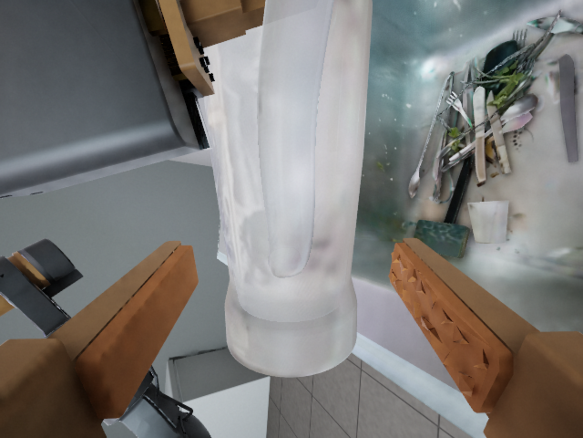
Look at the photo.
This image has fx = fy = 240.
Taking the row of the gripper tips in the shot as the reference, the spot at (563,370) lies below it.
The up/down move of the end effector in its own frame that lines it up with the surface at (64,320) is 220mm down.
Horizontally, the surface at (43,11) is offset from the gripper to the left.
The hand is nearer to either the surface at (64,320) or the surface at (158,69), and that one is the surface at (158,69).
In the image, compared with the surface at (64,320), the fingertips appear higher.
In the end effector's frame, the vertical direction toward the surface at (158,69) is up.
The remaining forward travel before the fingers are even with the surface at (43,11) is 44mm.
